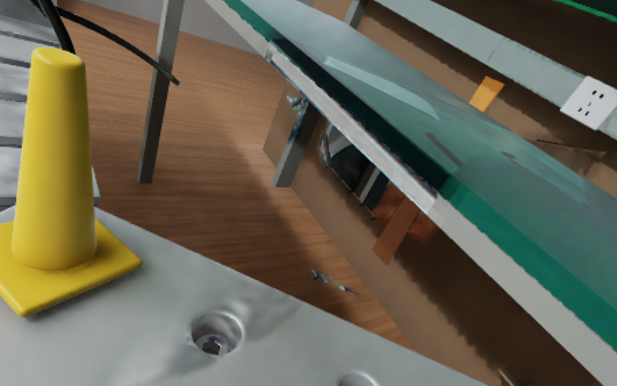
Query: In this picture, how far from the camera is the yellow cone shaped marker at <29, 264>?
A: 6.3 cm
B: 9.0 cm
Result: B
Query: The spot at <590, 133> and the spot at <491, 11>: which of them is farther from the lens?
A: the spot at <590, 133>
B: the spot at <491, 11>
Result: B
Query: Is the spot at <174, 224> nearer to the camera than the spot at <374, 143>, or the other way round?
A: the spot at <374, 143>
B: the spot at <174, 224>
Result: A
